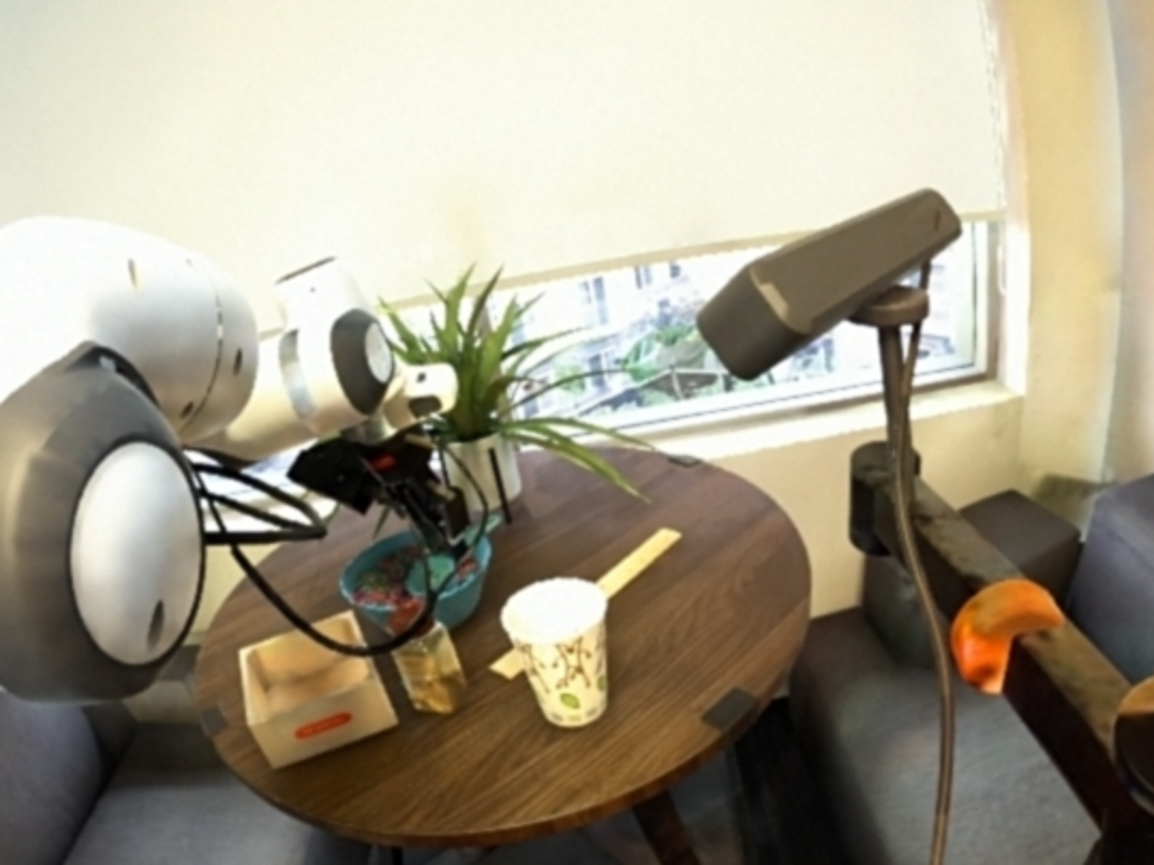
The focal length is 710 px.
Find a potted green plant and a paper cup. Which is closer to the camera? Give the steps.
Potted green plant: at (489, 467), depth: about 94.2 cm
Paper cup: at (581, 664), depth: about 55.3 cm
Compare the depths: 55.3 < 94.2
Answer: paper cup
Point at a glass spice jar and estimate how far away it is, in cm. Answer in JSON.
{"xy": [424, 664], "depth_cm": 60.6}
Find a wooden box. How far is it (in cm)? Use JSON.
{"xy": [302, 709], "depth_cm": 57.2}
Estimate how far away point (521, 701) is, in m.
0.629
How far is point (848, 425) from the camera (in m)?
1.503
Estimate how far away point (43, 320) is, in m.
0.216
